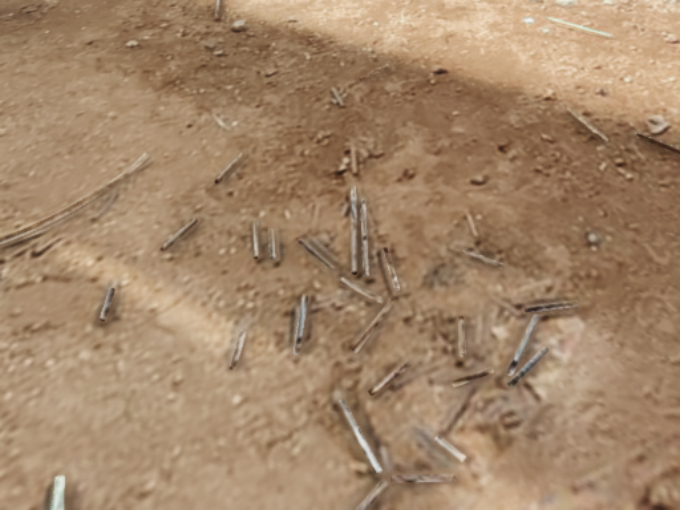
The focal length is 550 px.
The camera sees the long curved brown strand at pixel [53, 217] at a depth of 33.0 centimetres.
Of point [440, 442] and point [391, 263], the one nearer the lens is point [440, 442].
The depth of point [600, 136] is 38.7 centimetres.
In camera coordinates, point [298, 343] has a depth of 27.4 centimetres.
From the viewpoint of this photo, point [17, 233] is 31.9 centimetres away.
